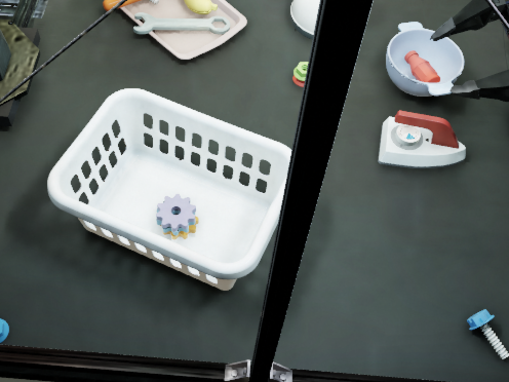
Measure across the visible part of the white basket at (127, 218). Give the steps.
Real span ~ 20.3 cm
Edge pixels: (139, 253), (201, 113)
Span in the image = sqrt((201 - 139)**2 + (253 - 113)**2) = 153 px
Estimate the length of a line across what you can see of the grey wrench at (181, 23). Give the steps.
Real span ~ 14.4 cm
Edge pixels: (143, 23), (229, 24)
Span in the image = sqrt((229 - 143)**2 + (24 - 23)**2) = 86 px
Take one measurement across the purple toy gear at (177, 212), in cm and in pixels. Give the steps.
Real span ~ 4.8 cm
Edge pixels: (159, 211), (194, 214)
Span in the image = sqrt((194 - 159)**2 + (214 - 211)**2) = 35 px
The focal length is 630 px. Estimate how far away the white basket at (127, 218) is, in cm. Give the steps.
Distance = focal length * real span / span in the image = 630 * 20.3 / 153 = 83.6 cm
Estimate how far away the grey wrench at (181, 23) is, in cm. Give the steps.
Distance = focal length * real span / span in the image = 630 * 14.4 / 86 = 105.5 cm
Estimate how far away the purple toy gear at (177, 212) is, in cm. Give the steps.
Distance = focal length * real span / span in the image = 630 * 4.8 / 35 = 86.4 cm
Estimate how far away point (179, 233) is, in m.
0.84
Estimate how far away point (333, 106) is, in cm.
32.0
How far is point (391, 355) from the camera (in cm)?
77.1
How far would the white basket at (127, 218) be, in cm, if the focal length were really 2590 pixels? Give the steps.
Distance = focal length * real span / span in the image = 2590 * 20.3 / 153 = 343.6 cm
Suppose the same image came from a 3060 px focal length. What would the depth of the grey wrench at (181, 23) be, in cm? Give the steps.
Distance = focal length * real span / span in the image = 3060 * 14.4 / 86 = 512.4 cm
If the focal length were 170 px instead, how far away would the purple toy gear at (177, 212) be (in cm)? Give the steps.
Distance = focal length * real span / span in the image = 170 * 4.8 / 35 = 23.3 cm
